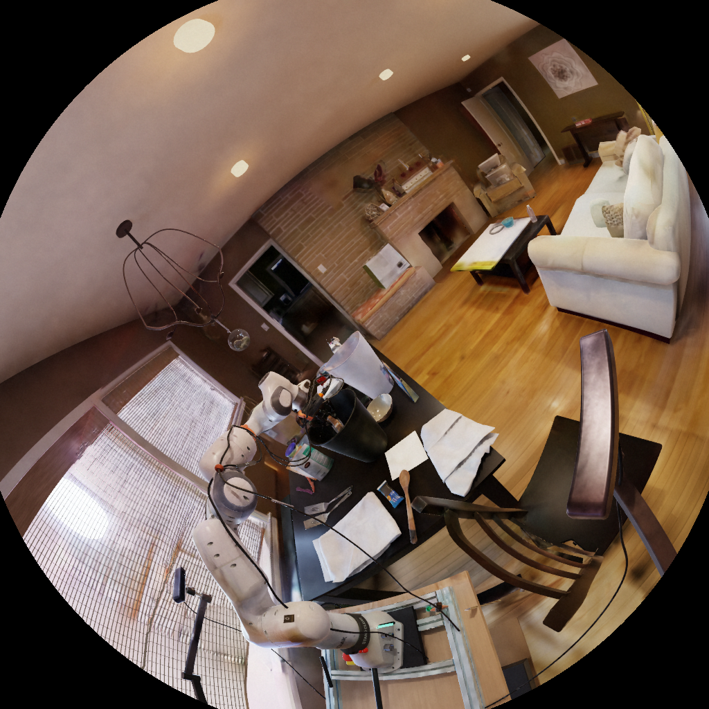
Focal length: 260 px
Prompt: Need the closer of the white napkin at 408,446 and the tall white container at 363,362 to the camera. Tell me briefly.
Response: Closer: the white napkin

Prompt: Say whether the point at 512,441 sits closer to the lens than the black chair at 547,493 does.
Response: No

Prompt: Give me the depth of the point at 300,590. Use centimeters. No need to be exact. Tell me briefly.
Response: 107 cm or so.

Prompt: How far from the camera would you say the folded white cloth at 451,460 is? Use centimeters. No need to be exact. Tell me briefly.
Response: Roughly 78 cm from the viewpoint.

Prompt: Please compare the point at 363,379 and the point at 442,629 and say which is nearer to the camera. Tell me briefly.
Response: The nearer one is the point at 442,629.

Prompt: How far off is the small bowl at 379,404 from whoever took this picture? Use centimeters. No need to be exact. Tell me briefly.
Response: Estimated at 130 cm.

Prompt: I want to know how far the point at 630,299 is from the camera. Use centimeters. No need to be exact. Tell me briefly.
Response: Its depth is about 89 cm.

